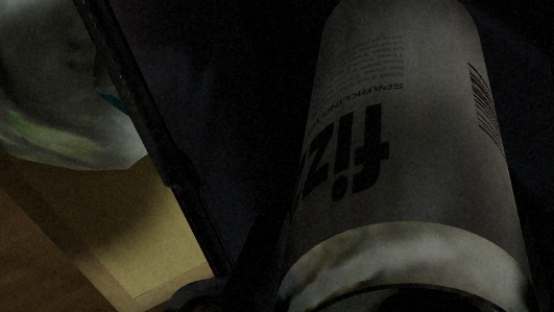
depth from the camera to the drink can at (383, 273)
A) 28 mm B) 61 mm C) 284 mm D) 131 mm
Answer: D
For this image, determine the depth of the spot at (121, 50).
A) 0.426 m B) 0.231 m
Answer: B
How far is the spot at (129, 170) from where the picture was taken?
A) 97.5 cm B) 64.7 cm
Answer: B
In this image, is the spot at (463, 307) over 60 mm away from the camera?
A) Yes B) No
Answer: A
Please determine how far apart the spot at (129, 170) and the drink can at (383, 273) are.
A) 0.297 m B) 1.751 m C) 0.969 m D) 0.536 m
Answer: D
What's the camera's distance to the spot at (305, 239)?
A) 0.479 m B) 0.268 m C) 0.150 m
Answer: C
